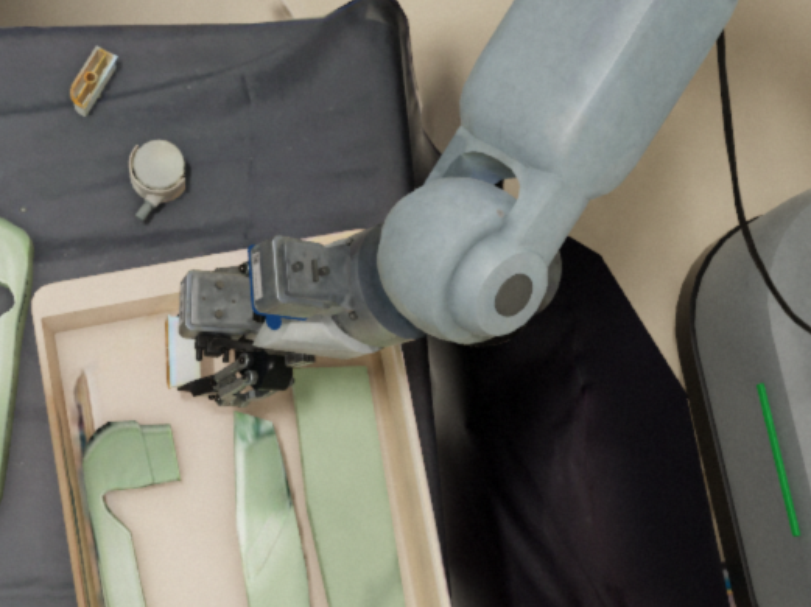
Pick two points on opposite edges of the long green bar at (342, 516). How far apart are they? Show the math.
Actual size ~ 6.7 cm
Edges: (309, 521), (390, 509)
Apparent size = sqrt((390 - 309)**2 + (521 - 509)**2) = 82 px
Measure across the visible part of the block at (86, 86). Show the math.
Actual size ~ 5.9 cm
Edges: (74, 107), (108, 52)
Apparent size = sqrt((108 - 74)**2 + (107 - 52)**2) = 65 px
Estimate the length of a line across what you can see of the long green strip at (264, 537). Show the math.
Actual size ~ 4.8 cm
Edges: (238, 541), (298, 532)
Apparent size = sqrt((298 - 238)**2 + (541 - 532)**2) = 61 px
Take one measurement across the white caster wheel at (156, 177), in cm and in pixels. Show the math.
Actual size ~ 5.3 cm
Edges: (154, 140), (159, 203)
Apparent size = sqrt((159 - 154)**2 + (203 - 140)**2) = 63 px
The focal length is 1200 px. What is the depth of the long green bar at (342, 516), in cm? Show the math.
Distance = focal length * actual size / apparent size = 1200 * 6.7 / 82 = 98.0 cm
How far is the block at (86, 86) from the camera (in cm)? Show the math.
Distance = focal length * actual size / apparent size = 1200 * 5.9 / 65 = 108.9 cm
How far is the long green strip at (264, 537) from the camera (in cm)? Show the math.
Distance = focal length * actual size / apparent size = 1200 * 4.8 / 61 = 94.4 cm
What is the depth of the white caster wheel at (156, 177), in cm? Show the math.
Distance = focal length * actual size / apparent size = 1200 * 5.3 / 63 = 101.0 cm
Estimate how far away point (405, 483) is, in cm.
100.5
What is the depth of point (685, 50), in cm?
65.4
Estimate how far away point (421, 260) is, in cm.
66.2
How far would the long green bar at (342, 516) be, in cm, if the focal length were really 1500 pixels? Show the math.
Distance = focal length * actual size / apparent size = 1500 * 6.7 / 82 = 122.6 cm
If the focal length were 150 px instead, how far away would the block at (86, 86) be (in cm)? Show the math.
Distance = focal length * actual size / apparent size = 150 * 5.9 / 65 = 13.6 cm
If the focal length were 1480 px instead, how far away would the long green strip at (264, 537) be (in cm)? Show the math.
Distance = focal length * actual size / apparent size = 1480 * 4.8 / 61 = 116.5 cm
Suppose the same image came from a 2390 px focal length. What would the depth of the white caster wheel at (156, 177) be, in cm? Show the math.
Distance = focal length * actual size / apparent size = 2390 * 5.3 / 63 = 201.1 cm
